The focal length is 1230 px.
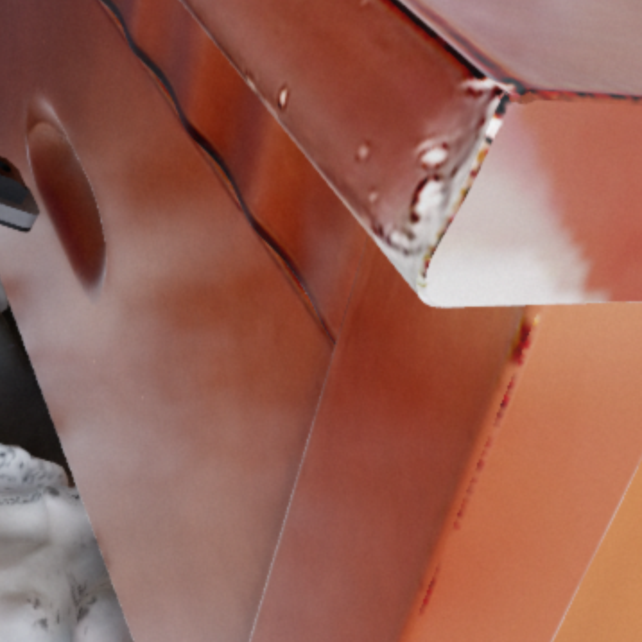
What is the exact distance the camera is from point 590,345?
169 mm

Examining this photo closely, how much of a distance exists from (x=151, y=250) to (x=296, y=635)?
12.8 centimetres

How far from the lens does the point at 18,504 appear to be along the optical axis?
43.9cm

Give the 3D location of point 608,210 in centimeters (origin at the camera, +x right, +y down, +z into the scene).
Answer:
(3.5, -1.3, 15.1)

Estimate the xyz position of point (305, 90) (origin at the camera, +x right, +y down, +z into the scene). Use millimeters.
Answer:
(-2, -32, 170)

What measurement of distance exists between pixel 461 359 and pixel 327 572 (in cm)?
6.0

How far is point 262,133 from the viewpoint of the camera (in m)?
0.253

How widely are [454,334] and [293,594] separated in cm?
7.7

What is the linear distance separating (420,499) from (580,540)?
0.092ft

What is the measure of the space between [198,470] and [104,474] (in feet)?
0.266

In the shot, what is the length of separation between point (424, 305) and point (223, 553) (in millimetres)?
120

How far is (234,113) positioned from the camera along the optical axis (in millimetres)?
271

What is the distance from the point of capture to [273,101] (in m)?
0.178

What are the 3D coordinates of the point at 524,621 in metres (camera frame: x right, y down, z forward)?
(0.034, 0.050, 0.203)

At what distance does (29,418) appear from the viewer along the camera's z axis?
53.5cm

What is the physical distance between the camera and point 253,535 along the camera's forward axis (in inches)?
10.55

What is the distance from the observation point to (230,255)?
275 millimetres

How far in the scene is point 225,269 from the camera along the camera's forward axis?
27.8 centimetres
